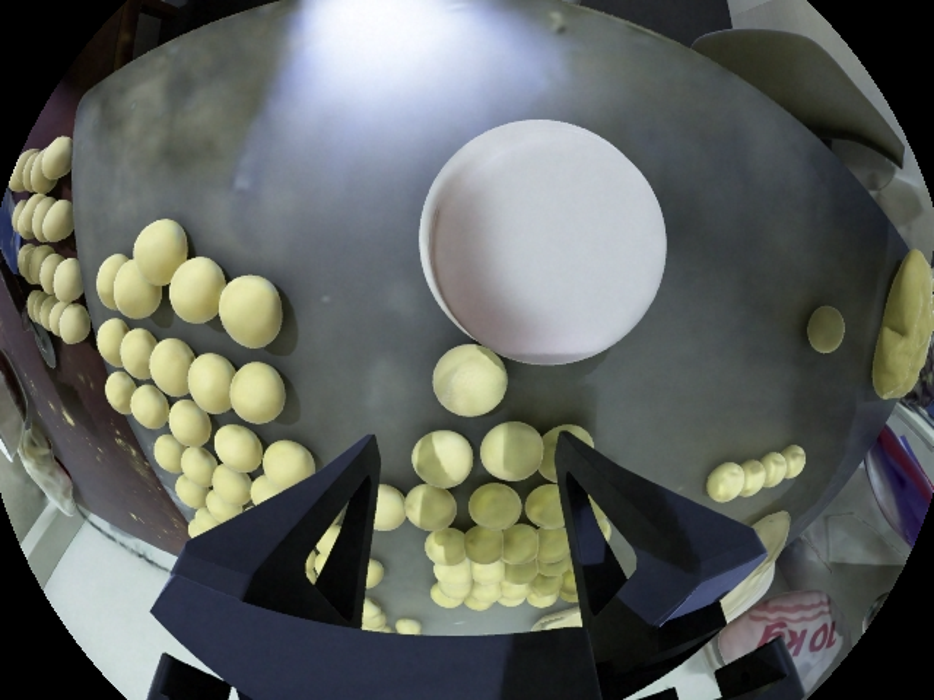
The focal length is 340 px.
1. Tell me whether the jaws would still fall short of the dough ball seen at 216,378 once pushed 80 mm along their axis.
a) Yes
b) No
b
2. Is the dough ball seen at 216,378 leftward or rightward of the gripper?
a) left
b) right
a
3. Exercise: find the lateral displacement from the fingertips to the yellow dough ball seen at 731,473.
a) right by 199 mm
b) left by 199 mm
a
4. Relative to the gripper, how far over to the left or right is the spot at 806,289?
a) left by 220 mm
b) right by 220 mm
b
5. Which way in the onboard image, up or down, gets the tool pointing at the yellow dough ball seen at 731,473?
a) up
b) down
b
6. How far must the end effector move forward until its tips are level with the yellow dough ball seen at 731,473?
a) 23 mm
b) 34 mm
b
